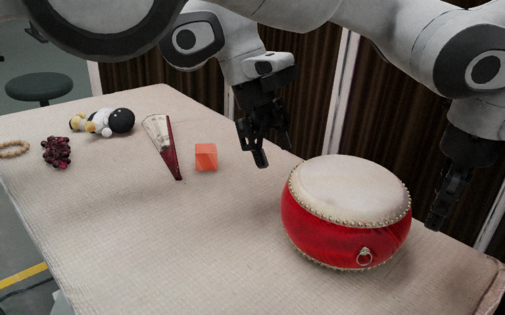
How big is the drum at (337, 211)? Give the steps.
True size ~ 22.3 cm
Endpoints: (280, 197), (409, 229)
Apparent size = sqrt((409 - 280)**2 + (229 - 197)**2) = 133 px
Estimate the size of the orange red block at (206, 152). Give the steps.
True size ~ 6.8 cm
Endpoints: (206, 143), (206, 170)
Apparent size = 170 - 143 = 27 px
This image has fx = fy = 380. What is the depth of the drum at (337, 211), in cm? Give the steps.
Depth = focal length * true size / apparent size = 380 * 22.3 / 133 = 63.7 cm
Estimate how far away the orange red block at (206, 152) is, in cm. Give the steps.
Depth = focal length * true size / apparent size = 380 * 6.8 / 27 = 95.7 cm
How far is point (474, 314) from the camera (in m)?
0.601
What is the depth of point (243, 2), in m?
0.335
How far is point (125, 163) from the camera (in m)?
0.938
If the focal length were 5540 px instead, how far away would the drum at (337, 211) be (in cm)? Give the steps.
Depth = focal length * true size / apparent size = 5540 * 22.3 / 133 = 928.9 cm
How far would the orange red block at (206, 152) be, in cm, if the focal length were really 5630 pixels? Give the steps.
Depth = focal length * true size / apparent size = 5630 * 6.8 / 27 = 1417.9 cm
